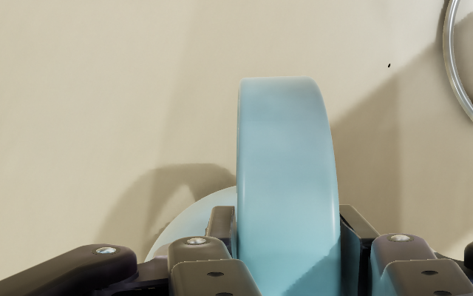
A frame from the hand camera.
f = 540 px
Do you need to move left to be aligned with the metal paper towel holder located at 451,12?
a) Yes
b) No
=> b)
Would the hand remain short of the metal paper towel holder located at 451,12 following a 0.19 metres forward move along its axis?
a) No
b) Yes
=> a)
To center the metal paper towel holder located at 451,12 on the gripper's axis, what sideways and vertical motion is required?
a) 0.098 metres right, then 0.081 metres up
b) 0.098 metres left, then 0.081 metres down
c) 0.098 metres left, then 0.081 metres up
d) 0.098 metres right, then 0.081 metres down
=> a)
